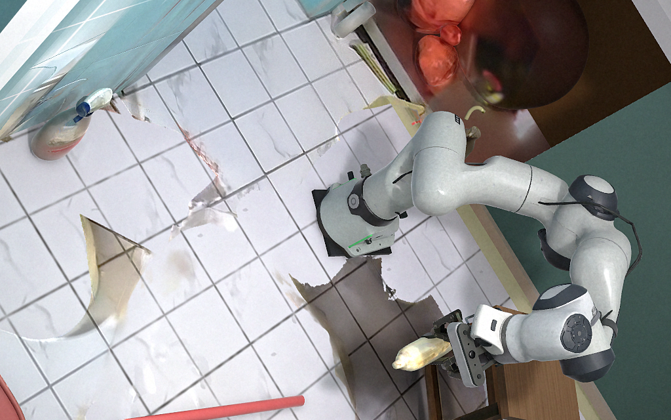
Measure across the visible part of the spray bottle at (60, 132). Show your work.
Physical size ≈ 7.1 cm
Endpoints: (48, 120), (74, 146)
Size in pixels = √((74 − 48)² + (146 − 120)²) = 37 px
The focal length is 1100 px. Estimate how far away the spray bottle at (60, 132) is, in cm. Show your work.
Distance = focal length × physical size / size in pixels = 1100 × 7.1 / 37 = 211.1 cm
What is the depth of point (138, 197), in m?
2.289
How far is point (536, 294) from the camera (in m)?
2.863
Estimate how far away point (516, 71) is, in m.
2.832
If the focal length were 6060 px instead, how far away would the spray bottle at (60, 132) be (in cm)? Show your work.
Distance = focal length × physical size / size in pixels = 6060 × 7.1 / 37 = 1162.9 cm
